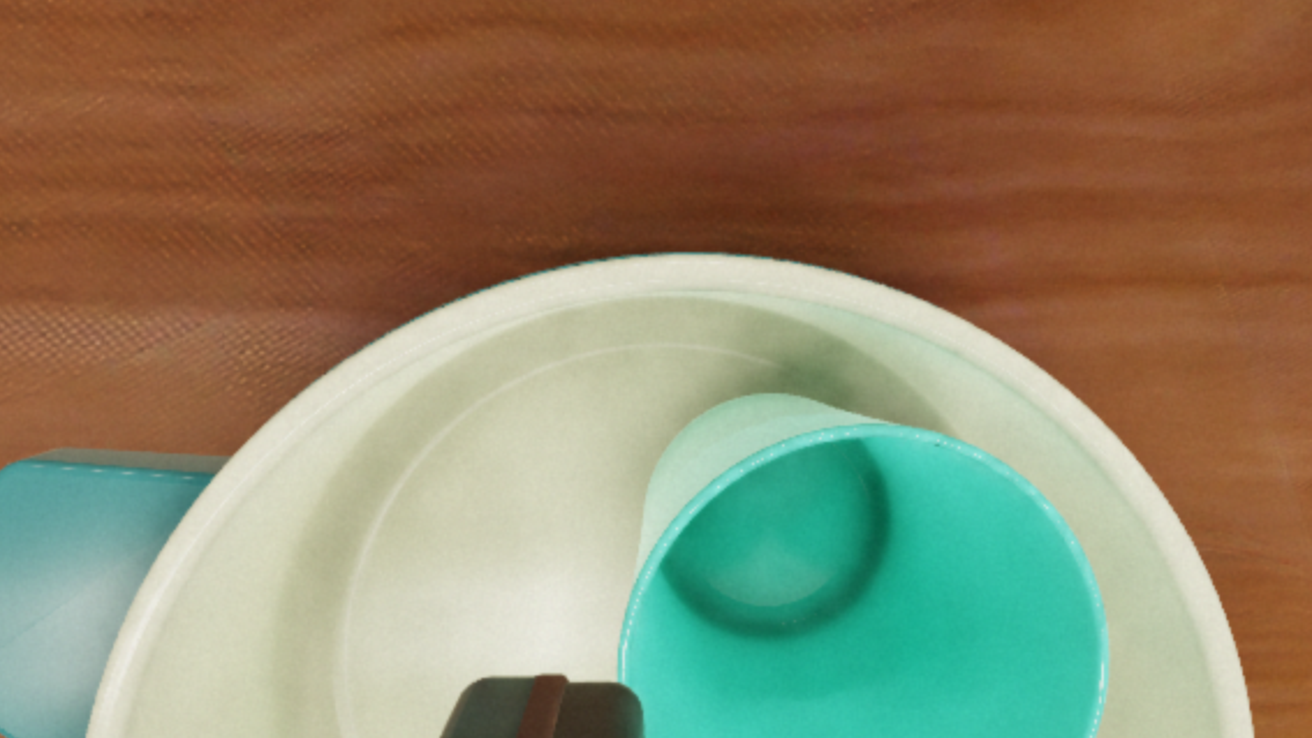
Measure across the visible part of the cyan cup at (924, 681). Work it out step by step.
True span ≈ 5.0 cm
Edges: (627, 607), (1098, 725)
Span in pixels = √((1098 - 627)² + (725 - 607)²) = 486 px
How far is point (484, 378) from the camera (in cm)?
15.7
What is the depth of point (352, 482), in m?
0.15
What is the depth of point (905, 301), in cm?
10.5
